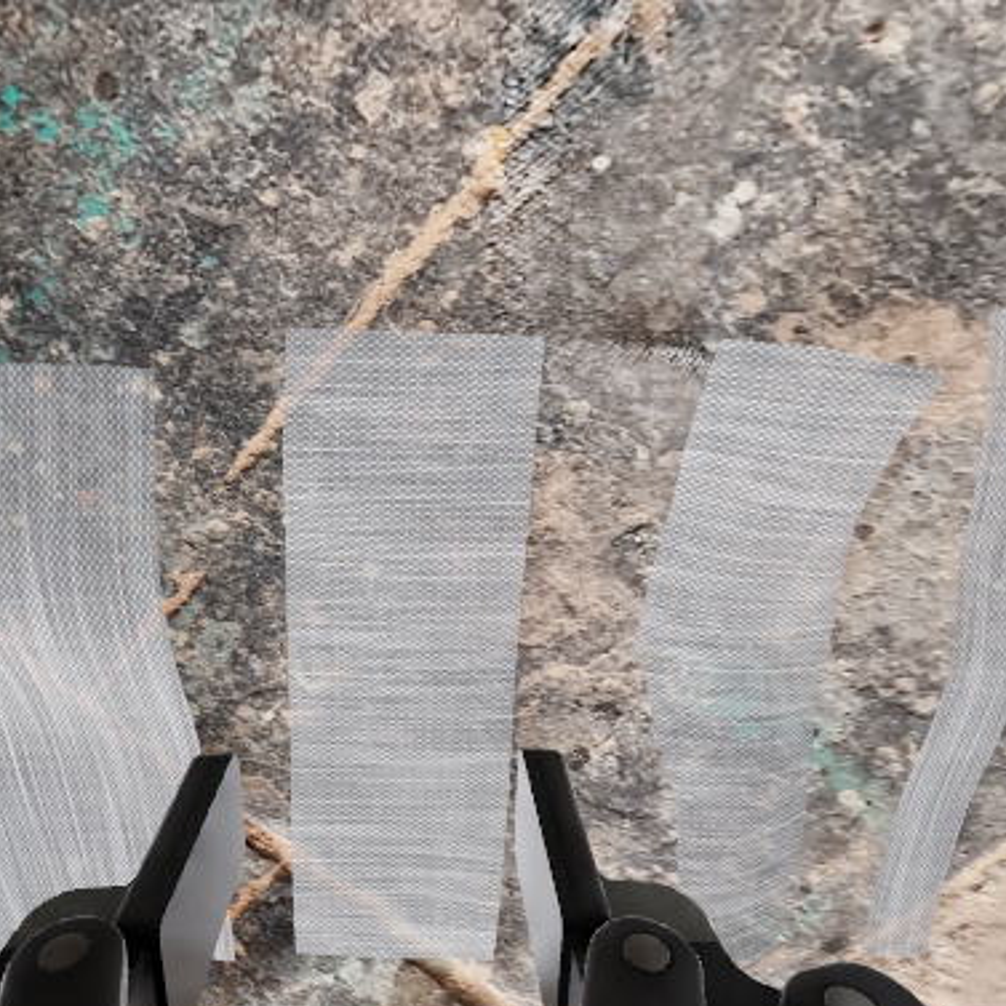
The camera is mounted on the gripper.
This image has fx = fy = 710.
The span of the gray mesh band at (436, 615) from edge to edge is ninety-nine millimetres.
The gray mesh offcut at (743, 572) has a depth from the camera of two hundred ninety-two millimetres.
